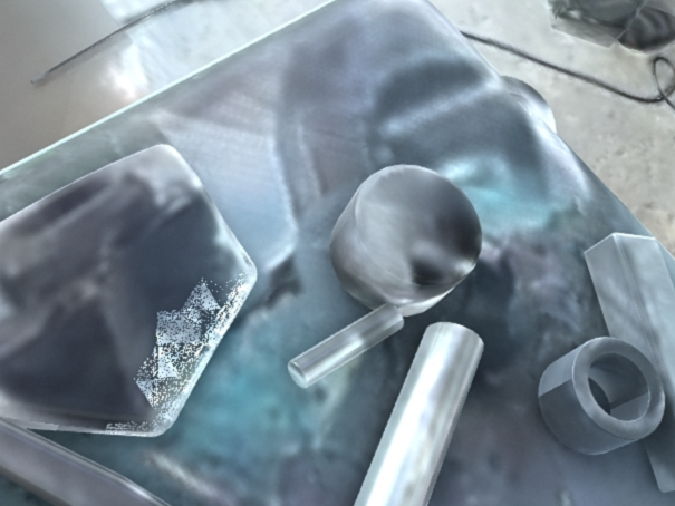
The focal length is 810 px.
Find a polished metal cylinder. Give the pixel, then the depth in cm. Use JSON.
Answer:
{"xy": [412, 435], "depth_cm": 14.1}

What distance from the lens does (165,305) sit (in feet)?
0.48

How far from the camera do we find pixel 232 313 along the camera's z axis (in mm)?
150

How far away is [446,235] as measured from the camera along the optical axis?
152 mm

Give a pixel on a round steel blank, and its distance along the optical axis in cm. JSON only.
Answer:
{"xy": [431, 229], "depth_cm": 15.2}

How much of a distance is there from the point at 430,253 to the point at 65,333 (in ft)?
0.22

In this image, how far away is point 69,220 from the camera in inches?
5.51

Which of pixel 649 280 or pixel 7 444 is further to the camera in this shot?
pixel 649 280

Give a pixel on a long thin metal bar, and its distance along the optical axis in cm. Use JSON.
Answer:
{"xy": [89, 496], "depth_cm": 12.4}

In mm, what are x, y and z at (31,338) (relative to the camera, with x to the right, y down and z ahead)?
(-51, 14, 131)

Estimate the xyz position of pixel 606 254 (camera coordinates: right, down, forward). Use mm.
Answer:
(57, 0, 174)

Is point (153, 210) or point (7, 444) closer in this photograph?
point (7, 444)

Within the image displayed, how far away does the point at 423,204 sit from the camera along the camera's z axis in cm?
15.3

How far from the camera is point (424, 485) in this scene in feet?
0.45

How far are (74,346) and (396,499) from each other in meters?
0.06

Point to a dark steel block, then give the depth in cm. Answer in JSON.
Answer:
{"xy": [77, 314], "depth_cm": 13.7}

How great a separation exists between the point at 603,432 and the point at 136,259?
0.297ft

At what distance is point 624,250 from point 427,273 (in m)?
0.05

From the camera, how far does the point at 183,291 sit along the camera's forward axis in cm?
14.8

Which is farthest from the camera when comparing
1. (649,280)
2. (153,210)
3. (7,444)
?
(649,280)

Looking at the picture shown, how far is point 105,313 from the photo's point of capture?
0.458 ft

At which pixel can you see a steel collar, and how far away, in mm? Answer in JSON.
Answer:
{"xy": [629, 383], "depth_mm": 161}
